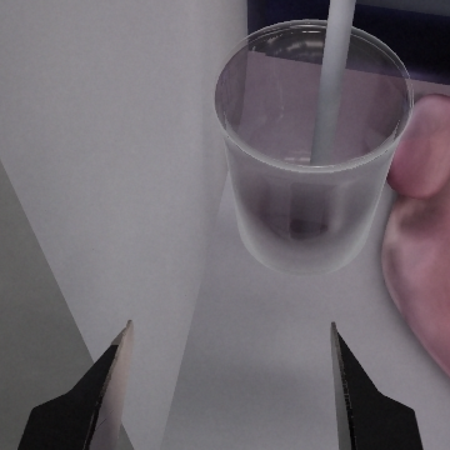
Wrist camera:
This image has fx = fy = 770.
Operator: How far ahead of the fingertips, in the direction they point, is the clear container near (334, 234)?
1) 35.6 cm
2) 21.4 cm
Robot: 2
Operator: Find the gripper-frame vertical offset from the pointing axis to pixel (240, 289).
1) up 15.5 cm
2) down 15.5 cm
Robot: 2
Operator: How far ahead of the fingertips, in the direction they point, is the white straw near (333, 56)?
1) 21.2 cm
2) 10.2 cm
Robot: 1
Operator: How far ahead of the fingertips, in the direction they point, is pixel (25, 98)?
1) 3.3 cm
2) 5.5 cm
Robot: 1
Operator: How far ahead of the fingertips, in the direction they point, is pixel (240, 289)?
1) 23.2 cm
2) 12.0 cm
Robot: 1
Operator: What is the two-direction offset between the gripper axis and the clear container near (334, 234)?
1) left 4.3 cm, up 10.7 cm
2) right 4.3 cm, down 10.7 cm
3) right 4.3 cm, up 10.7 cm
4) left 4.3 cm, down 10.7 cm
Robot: 2
